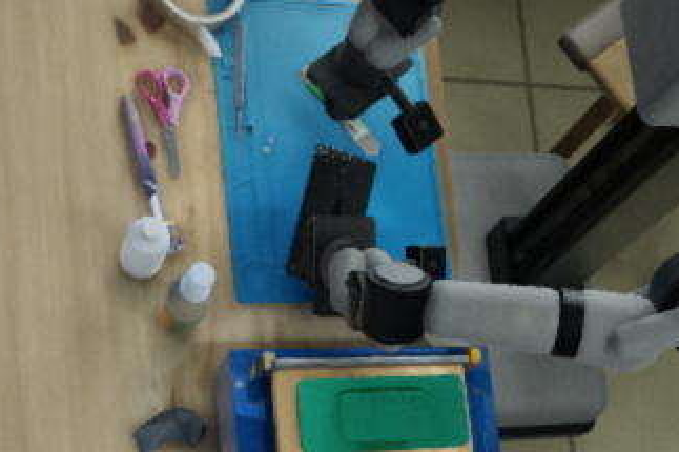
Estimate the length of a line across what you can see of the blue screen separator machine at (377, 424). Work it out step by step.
Actual size ≈ 28.5 cm
Edge pixels: (219, 433), (496, 418)
Size in the image = √((496 − 219)² + (433 − 418)²) = 277 px
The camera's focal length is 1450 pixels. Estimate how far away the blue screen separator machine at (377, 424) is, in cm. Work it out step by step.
Distance = focal length × actual size ÷ size in the image = 1450 × 28.5 ÷ 277 = 149.2 cm
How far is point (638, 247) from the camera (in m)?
2.72
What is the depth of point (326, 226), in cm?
147.1
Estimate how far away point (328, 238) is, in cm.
147.4
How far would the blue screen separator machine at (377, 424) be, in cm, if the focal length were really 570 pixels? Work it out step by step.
Distance = focal length × actual size ÷ size in the image = 570 × 28.5 ÷ 277 = 58.6 cm
